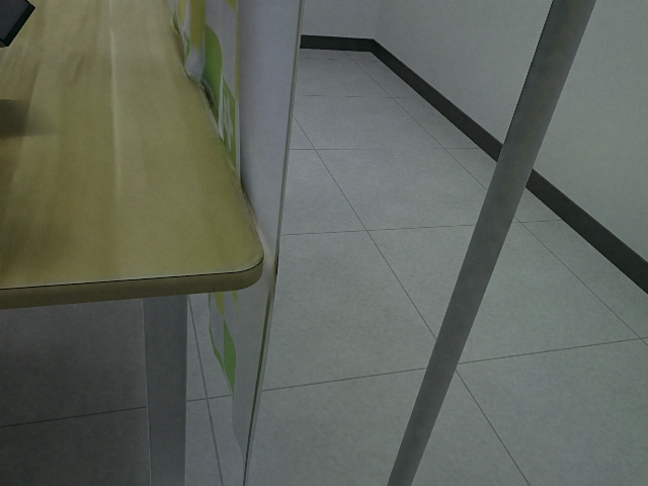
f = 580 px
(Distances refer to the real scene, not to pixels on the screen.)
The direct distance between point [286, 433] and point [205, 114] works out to 0.774 metres.
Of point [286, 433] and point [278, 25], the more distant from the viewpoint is point [286, 433].
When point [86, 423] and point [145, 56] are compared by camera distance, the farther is point [86, 423].
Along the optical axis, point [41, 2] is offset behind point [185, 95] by 0.235 metres.
